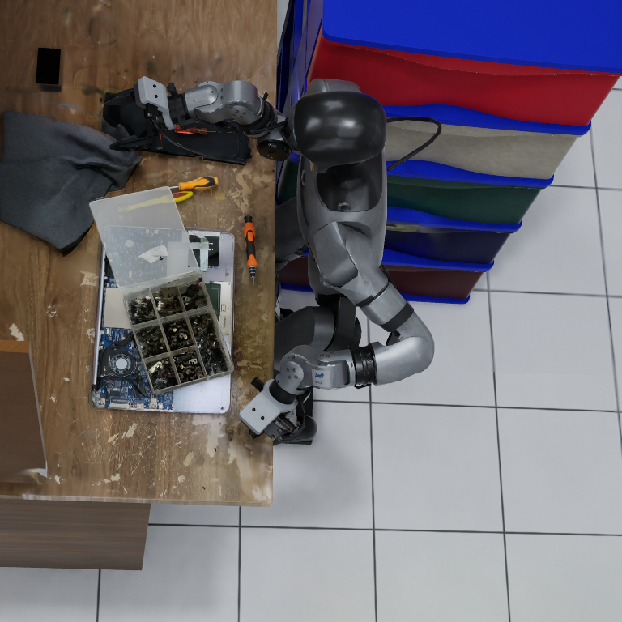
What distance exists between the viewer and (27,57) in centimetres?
250.7

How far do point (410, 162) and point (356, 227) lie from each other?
55.9 cm

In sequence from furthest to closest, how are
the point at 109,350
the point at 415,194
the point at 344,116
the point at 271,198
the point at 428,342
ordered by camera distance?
the point at 415,194
the point at 271,198
the point at 109,350
the point at 428,342
the point at 344,116

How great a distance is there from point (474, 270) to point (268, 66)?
80.1 cm

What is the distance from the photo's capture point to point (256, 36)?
2596 mm

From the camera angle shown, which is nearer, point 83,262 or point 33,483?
point 33,483

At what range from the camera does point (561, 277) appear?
3.372 metres

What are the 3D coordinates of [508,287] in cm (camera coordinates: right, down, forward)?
(49.3, -6.0, 334.0)

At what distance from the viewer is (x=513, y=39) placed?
2.252 meters

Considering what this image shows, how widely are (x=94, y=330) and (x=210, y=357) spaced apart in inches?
8.25

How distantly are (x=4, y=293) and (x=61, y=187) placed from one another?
0.213 meters

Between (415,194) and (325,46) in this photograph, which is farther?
(415,194)

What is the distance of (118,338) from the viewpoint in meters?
2.312

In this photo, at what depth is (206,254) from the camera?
2398mm

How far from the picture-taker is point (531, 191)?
2740 mm

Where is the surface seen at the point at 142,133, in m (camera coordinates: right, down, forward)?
(-0.311, -0.329, 2.473)

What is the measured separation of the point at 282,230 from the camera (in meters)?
2.592
